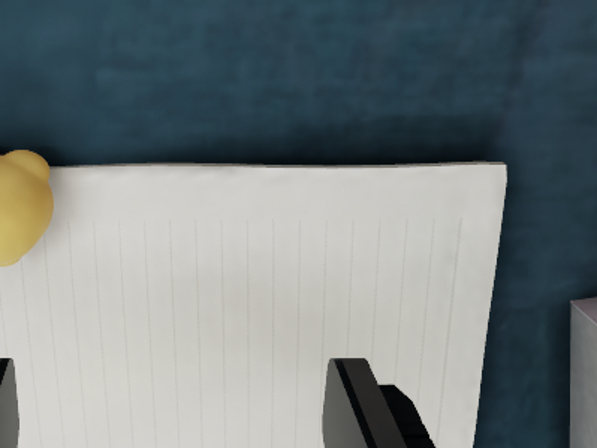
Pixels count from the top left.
Input: Where along the depth axis is the surface at <555, 200>, counting from the camera (cm)? Just the number.
Output: 24.9
Input: In terms of distance to the camera, which is greater: the surface at <356, 90> or the surface at <507, 406>?
Output: surface at <507, 406>
Input: What depth would a depth sensor at the camera report for the surface at <174, 158> (cm)? Just the number.
Output: 22.4
Input: Estimate the camera's range to the surface at <56, 396>. (in cm) Just the number.
Output: 24.0
Input: Tell me the distance from the viewpoint to the surface at <62, 207>. (in cm) Just the number.
Output: 21.9
